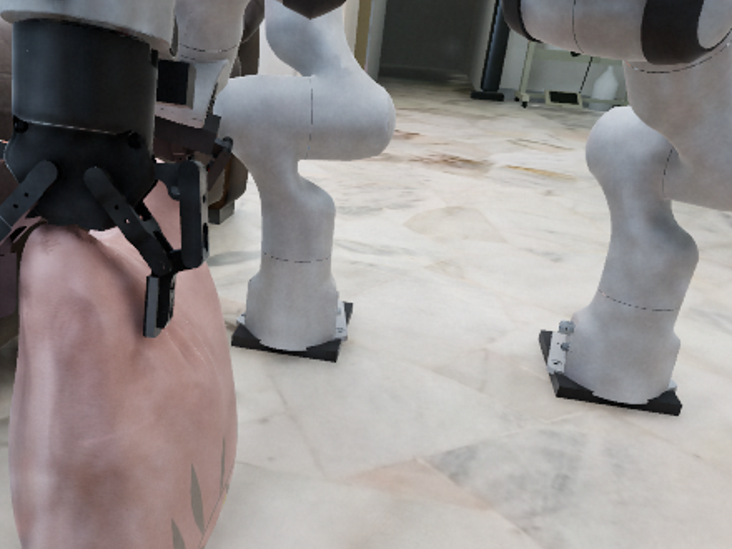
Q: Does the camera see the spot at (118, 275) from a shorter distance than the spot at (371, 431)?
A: yes
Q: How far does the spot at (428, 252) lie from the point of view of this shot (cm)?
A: around 156.6 centimeters
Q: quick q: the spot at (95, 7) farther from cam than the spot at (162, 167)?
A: no
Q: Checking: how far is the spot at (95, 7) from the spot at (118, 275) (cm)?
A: around 14.0 centimeters
